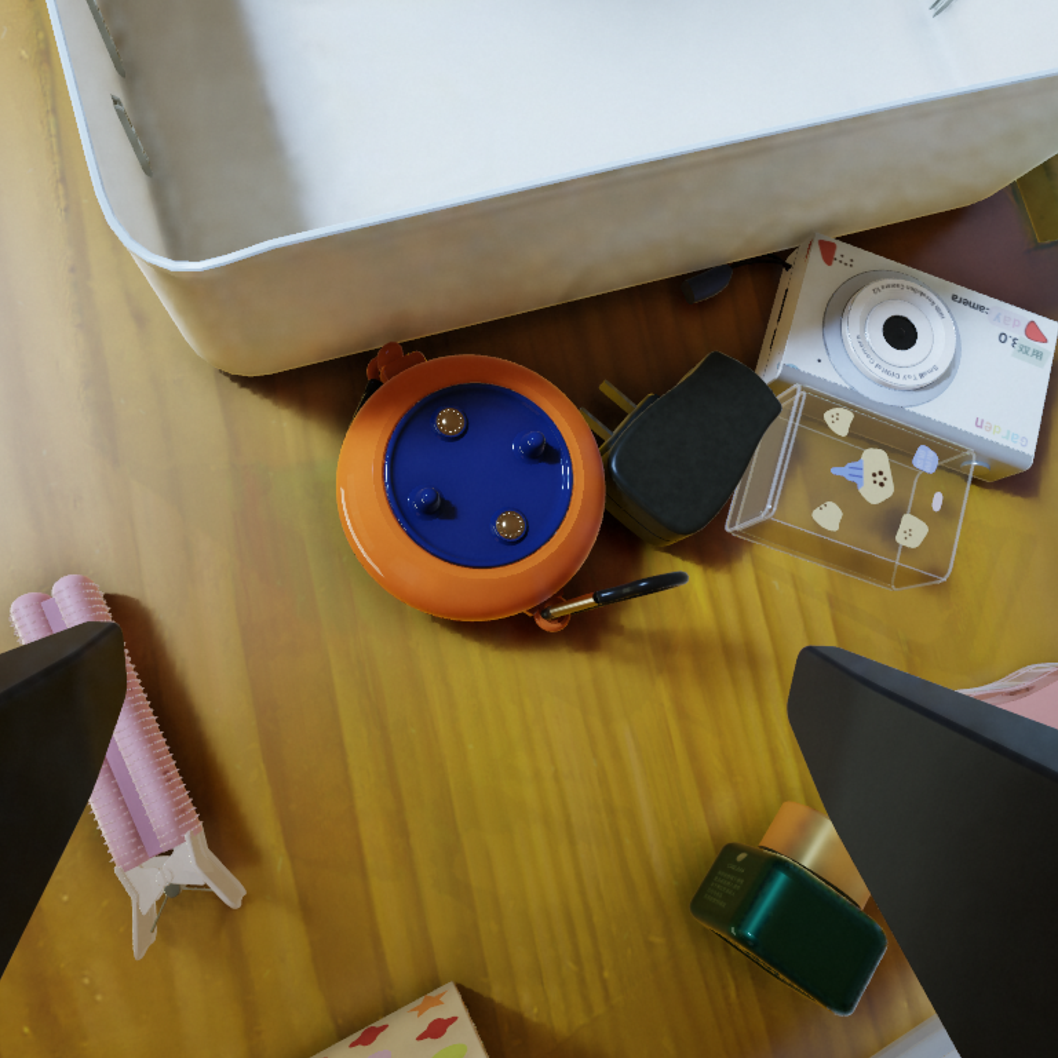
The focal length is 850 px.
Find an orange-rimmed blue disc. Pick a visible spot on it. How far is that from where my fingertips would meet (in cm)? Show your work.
Where the fingertips would meet: pixel (459, 674), depth: about 11.0 cm
Orange-rimmed blue disc: pixel (485, 500), depth: about 24.5 cm
Ahead = object depth - fingertip depth = 24.5 - 11.0 = 13.5 cm
Right of the fingertips: about 1.6 cm
Down from the fingertips: about -3.0 cm
Straight-line distance = sqrt(ahead^2 + right^2 + down^2) = sqrt(13.5^2 + 1.6^2 + (-3.0)^2) = 13.9 cm
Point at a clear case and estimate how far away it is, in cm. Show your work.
Pixel: (817, 451)
Opposite edges: (829, 568), (884, 414)
Size in the image = sqrt((884 - 829)^2 + (568 - 414)^2) = 164 px
True size: about 5.1 cm
Depth = focal length * true size / size in the image = 850 * 5.1 / 164 = 26.4 cm
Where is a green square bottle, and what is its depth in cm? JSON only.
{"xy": [807, 948], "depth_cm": 22.5}
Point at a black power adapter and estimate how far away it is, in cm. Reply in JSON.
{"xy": [655, 462], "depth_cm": 26.2}
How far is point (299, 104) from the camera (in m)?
0.298
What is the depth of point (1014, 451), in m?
0.279
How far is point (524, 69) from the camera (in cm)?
30.9
